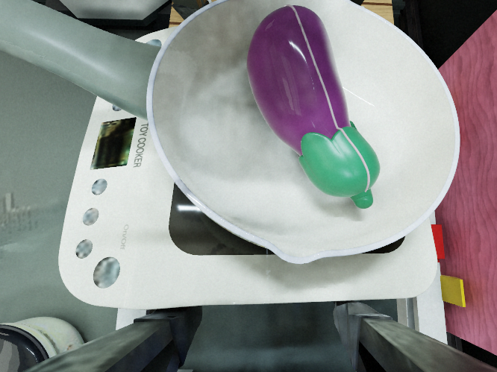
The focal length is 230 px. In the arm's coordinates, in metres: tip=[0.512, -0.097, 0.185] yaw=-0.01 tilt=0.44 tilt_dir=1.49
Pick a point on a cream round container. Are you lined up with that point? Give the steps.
Cream round container: pixel (47, 329)
Spot straight below the gripper: (266, 266)
Error right in the picture ≈ -0.236 m
Error up in the picture ≈ -0.061 m
Picture right, in the arm's axes = (cos(yaw), sin(yaw)) = (cos(-0.01), sin(-0.01)) = (1.000, -0.010)
Picture up, in the arm's axes = (-sin(yaw), cos(yaw)) = (0.010, 1.000)
Move = error right × picture right + error up × picture up = -0.236 × (1.000, -0.010) + (-0.061) × (0.010, 1.000) = (-0.237, -0.059) m
Target = tip + move = (0.512, -0.097) + (-0.237, -0.059) = (0.275, -0.156) m
Length of the move = √((-0.237)² + (-0.059)²) = 0.244 m
Lined up (within 0.02 m)? 0.244 ≥ 0.02, so no
